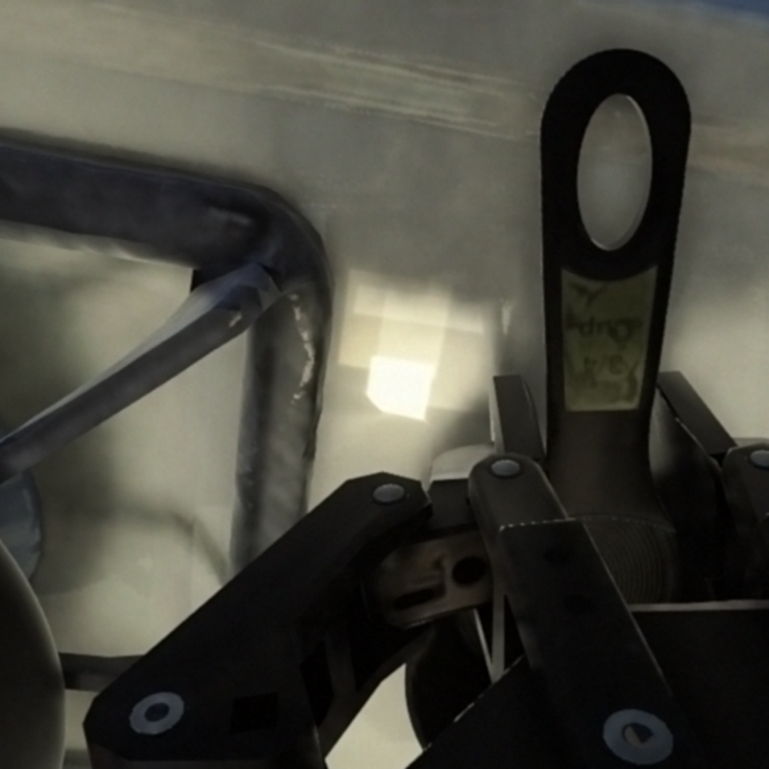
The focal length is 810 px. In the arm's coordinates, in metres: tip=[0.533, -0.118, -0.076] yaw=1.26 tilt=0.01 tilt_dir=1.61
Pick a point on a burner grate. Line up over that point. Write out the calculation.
Burner grate: pixel (289, 302)
Going straight down, the gripper lands at: (567, 376)
Error right in the picture ~ -0.062 m
Error up in the picture ~ 0.023 m
Picture right, in the arm's axes = (cos(yaw), sin(yaw)) = (cos(1.26), sin(1.26)) = (0.306, 0.952)
Picture up, in the arm's axes = (-sin(yaw), cos(yaw)) = (-0.952, 0.306)
Move = error right * picture right + error up * picture up = -0.062 * (0.306, 0.952) + 0.023 * (-0.952, 0.306) = (-0.041, -0.052) m
Goal = tip + move = (0.533, -0.118) + (-0.041, -0.052) = (0.492, -0.170) m
Length of the move = sqrt((-0.041)**2 + (-0.052)**2) = 0.066 m
Lined up to begin with (within 0.02 m)? 0.066 >= 0.02, so no
